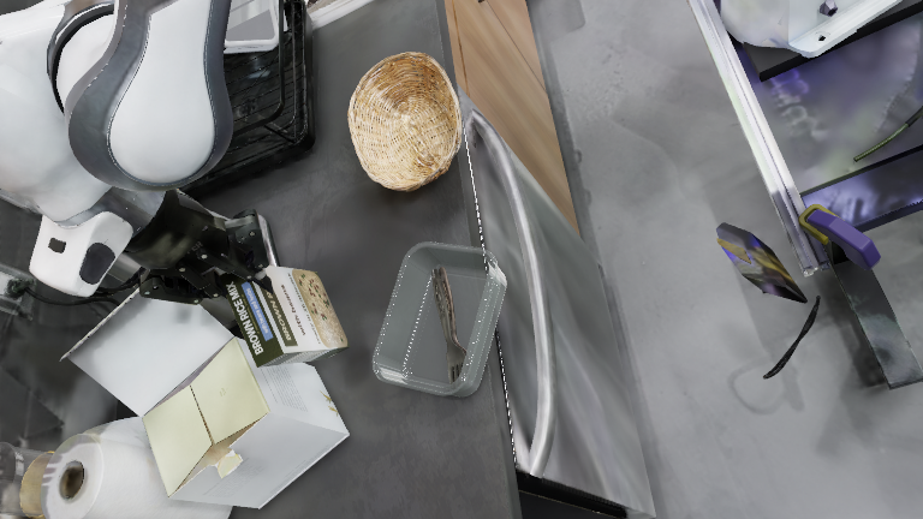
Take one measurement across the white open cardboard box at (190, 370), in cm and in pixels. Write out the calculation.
Actual size ≈ 30.0 cm
Edges: (129, 296), (286, 486)
Size in pixels = √((286 - 129)² + (486 - 296)²) = 246 px
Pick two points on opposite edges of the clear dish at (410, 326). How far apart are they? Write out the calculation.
Actual size ≈ 17.8 cm
Edges: (420, 391), (460, 245)
Size in pixels = √((460 - 420)² + (391 - 245)²) = 151 px
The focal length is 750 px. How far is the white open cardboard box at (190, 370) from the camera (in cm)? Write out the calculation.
Depth = focal length · actual size / size in pixels = 750 · 30.0 / 246 = 91.5 cm
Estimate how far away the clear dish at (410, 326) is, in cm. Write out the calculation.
Depth = focal length · actual size / size in pixels = 750 · 17.8 / 151 = 88.4 cm
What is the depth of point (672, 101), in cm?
189.7
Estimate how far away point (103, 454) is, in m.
0.829
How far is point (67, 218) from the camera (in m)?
0.569
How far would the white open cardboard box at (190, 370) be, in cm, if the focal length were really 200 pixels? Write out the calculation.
Depth = focal length · actual size / size in pixels = 200 · 30.0 / 246 = 24.4 cm
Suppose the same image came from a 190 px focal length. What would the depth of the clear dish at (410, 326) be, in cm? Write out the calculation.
Depth = focal length · actual size / size in pixels = 190 · 17.8 / 151 = 22.4 cm
